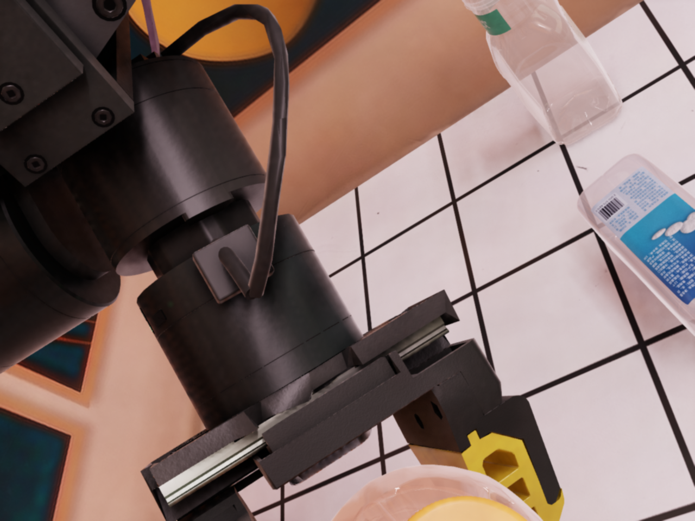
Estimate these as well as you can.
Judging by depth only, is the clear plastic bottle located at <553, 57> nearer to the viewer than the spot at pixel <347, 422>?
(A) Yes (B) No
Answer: B
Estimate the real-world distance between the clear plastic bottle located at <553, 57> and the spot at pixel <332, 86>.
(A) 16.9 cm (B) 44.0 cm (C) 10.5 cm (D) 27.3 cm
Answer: D
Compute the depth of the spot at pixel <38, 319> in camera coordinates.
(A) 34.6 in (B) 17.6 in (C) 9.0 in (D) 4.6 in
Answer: C
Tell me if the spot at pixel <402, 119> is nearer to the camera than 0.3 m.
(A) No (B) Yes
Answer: A
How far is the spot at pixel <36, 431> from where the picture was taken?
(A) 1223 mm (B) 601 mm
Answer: B
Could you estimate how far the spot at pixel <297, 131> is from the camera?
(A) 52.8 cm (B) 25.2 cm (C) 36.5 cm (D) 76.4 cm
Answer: D
